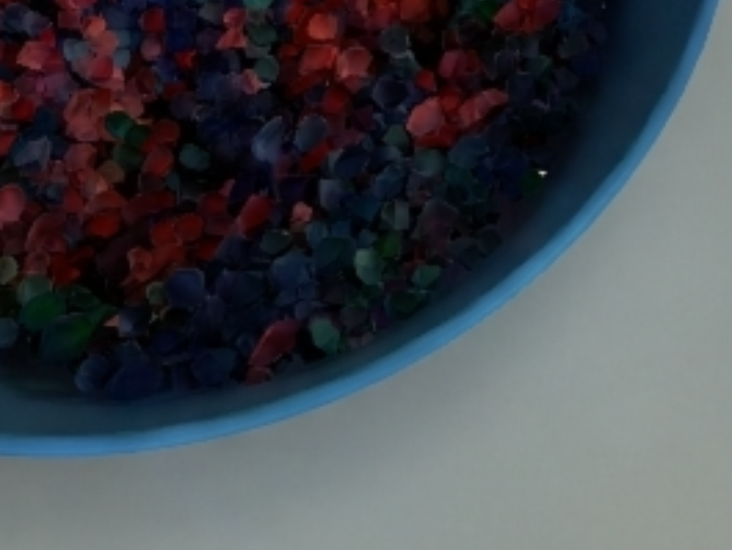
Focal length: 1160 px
Not the pixel distance, the real one: how far is point 4,498 from point 479,241?
It comes to 102 millimeters.

Not the pixel distance, the real one: how far is point 302,507 from point 468,103?
It comes to 77 millimeters.

Not the pixel distance, the real one: how far is point 263,167 from point 9,87?
It comes to 44 millimeters.

depth from camera for point 470,222
The camera is 165 millimeters from point 470,222.

